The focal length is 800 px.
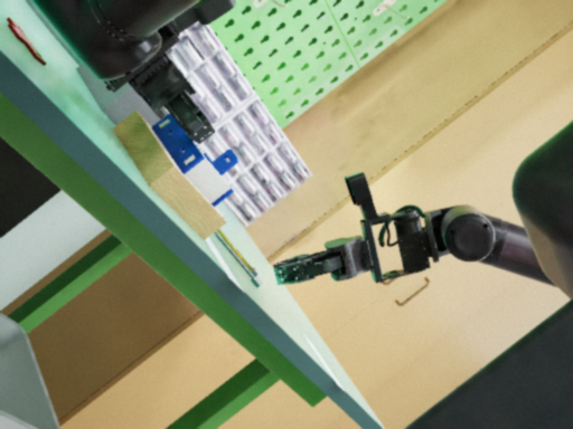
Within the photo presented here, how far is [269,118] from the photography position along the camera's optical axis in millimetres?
1893

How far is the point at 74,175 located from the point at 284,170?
1.049 metres

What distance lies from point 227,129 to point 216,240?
2.128 feet

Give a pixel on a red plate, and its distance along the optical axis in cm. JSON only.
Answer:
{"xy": [17, 30], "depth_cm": 87.5}

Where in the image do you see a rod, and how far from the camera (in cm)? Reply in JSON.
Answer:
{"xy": [242, 264], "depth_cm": 127.6}

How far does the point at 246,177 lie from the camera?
1974 mm

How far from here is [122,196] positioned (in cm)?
90.3

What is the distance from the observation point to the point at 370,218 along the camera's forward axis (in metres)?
1.264

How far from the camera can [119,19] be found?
28.31 inches

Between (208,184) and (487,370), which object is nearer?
(487,370)

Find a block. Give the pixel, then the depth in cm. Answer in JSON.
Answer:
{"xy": [127, 131], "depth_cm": 104.1}

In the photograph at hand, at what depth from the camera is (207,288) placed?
1258mm

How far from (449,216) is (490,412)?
27.12 inches

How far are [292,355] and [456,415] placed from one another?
0.646 metres

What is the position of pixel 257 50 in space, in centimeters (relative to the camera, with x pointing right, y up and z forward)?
(-7.0, 40.0, 195.4)

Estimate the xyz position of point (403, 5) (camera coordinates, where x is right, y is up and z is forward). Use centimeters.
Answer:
(30.4, 54.6, 208.6)

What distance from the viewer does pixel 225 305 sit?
1304 mm

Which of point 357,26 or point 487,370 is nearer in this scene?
point 487,370

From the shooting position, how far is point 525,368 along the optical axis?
0.628 metres
